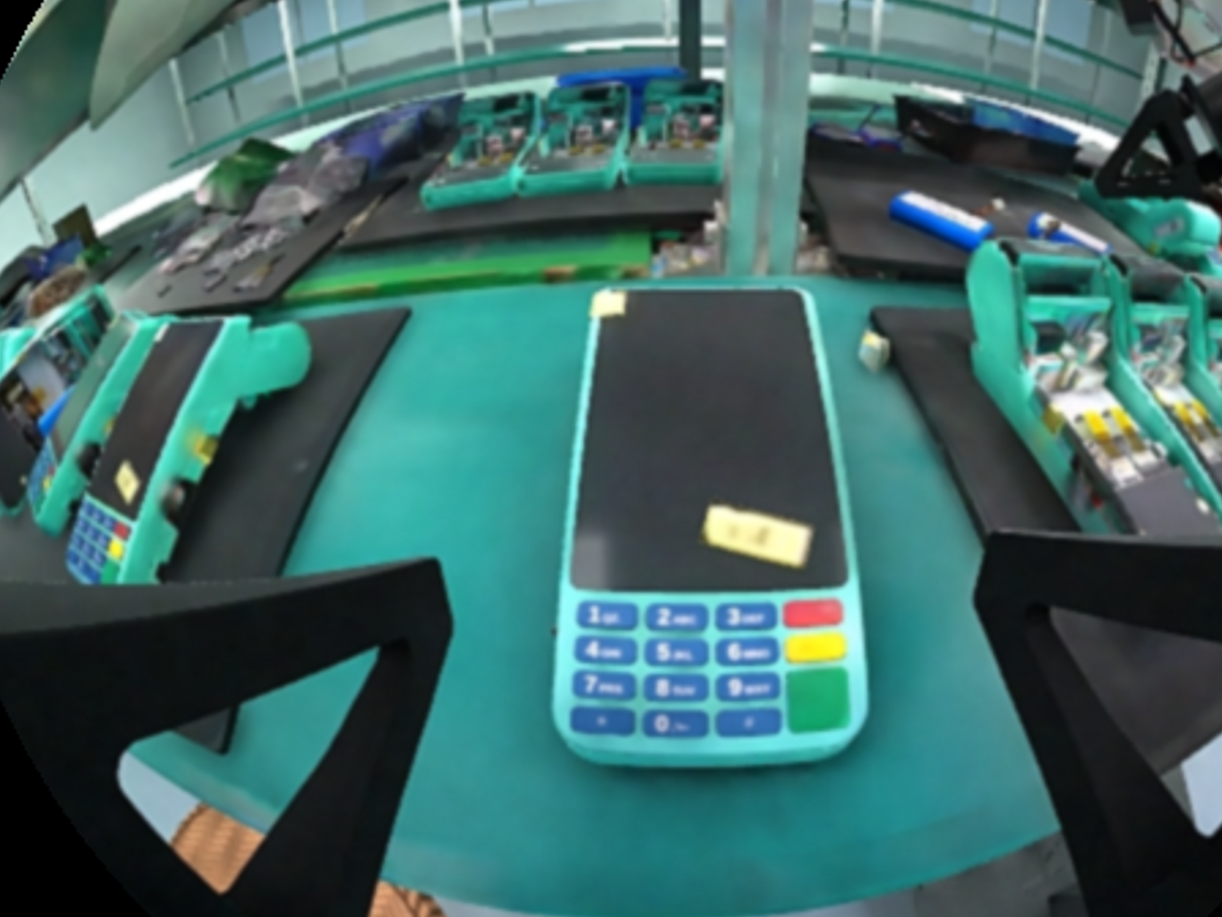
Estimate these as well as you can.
will need to grip the teal payment terminal @ (737, 465), how wide is it About 2.9 inches
